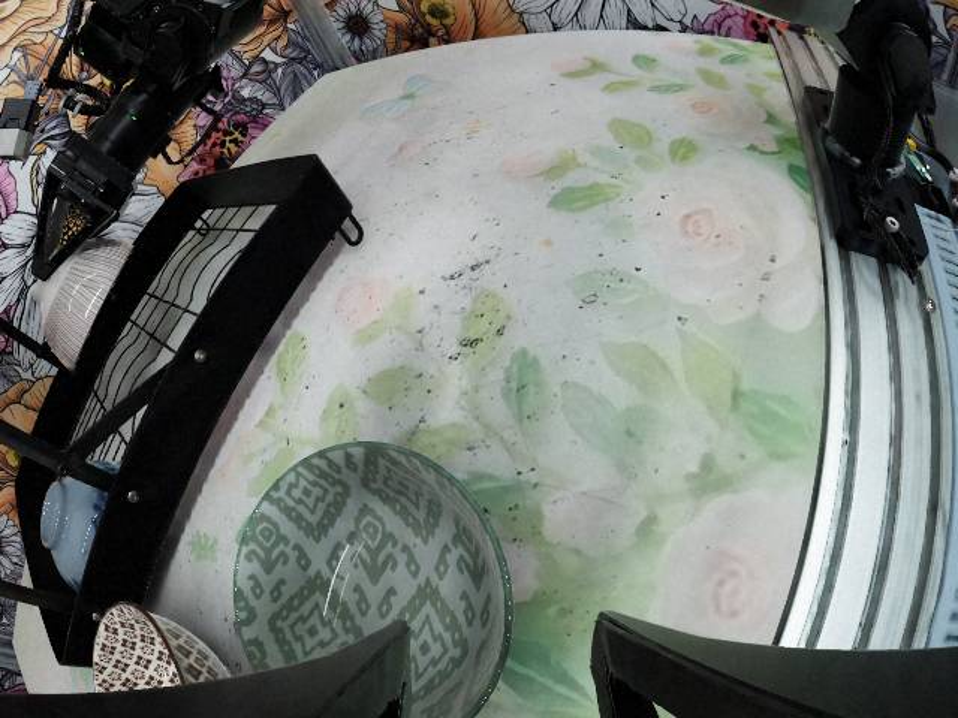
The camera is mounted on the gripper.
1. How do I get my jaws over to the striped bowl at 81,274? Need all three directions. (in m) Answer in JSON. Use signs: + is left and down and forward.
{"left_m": 0.282, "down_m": -0.125, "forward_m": 0.121}
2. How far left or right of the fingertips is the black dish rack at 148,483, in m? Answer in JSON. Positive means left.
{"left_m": 0.201}
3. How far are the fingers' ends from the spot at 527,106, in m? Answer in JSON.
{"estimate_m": 0.396}
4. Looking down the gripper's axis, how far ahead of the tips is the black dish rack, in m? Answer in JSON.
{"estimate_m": 0.121}
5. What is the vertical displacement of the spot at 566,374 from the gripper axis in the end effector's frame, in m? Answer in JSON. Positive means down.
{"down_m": -0.059}
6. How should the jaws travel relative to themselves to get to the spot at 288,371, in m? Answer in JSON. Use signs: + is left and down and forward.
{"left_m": 0.133, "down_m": -0.062, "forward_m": 0.192}
